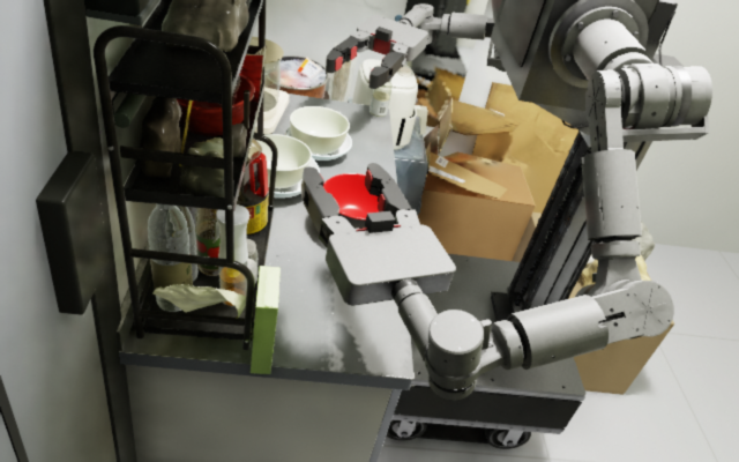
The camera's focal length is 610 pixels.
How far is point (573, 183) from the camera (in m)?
1.482
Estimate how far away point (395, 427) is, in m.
1.819
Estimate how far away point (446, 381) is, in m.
0.741
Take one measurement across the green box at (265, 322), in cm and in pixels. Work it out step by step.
True span ~ 18.4 cm
Edge pixels: (261, 374), (270, 266)
Span in the image = sqrt((270 - 261)**2 + (374 - 266)**2) = 108 px
